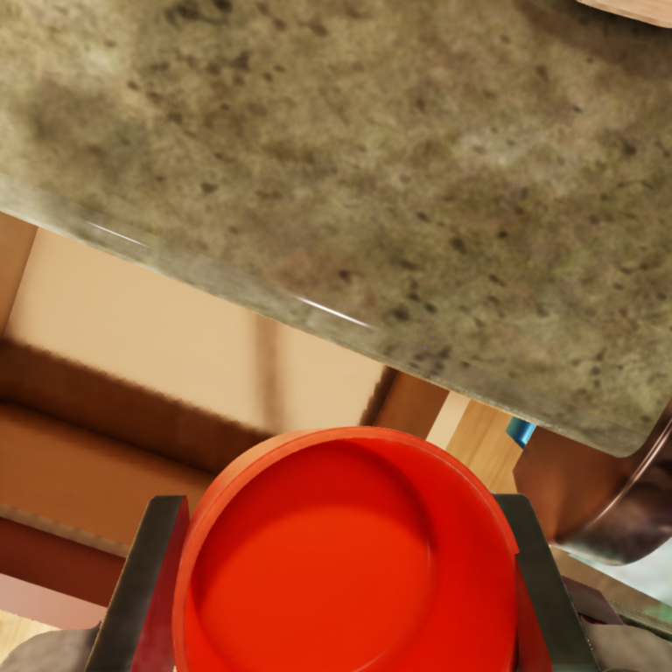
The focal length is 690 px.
As far as I can tell, the spot at pixel [279, 204] is 181 mm from the camera.
The depth of the spot at pixel [486, 148] is 180 mm.
The depth of the spot at pixel [543, 479] minus the depth of the spot at pixel [490, 591] comes out to 138 mm.
The distance between the lens and the spot at pixel [522, 279] is 190 mm.
The nearer to the camera, of the spot at pixel [118, 28] and the spot at pixel [81, 291], is the spot at pixel [118, 28].
